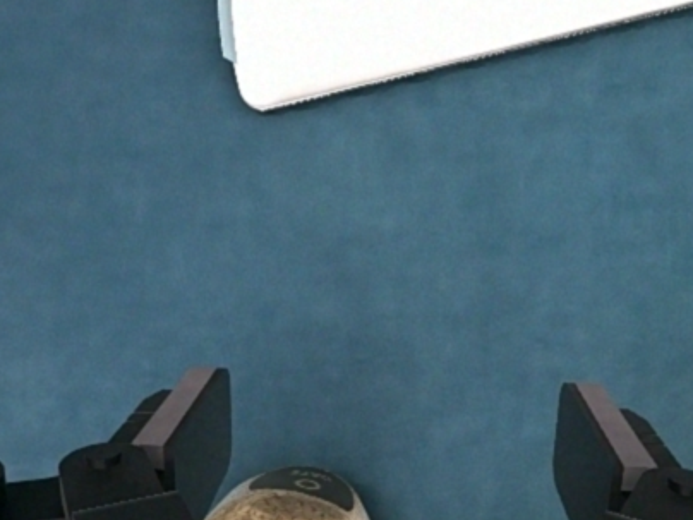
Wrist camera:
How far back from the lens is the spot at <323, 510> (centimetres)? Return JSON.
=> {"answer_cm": 30.8}
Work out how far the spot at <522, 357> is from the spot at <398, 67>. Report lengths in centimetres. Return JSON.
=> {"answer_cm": 14.9}
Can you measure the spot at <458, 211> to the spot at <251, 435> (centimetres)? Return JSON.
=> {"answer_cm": 15.0}
